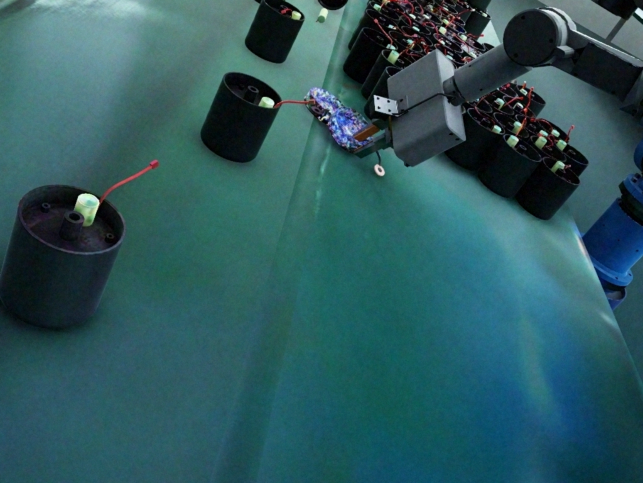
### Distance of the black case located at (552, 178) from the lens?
1083 millimetres

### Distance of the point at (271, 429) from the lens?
526 millimetres

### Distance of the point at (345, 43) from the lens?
1365 millimetres

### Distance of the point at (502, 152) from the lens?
1093 millimetres

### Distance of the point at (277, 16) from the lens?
1037 millimetres

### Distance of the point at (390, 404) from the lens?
611 millimetres

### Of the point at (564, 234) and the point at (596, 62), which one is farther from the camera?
the point at (564, 234)

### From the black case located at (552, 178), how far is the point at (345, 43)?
531 millimetres

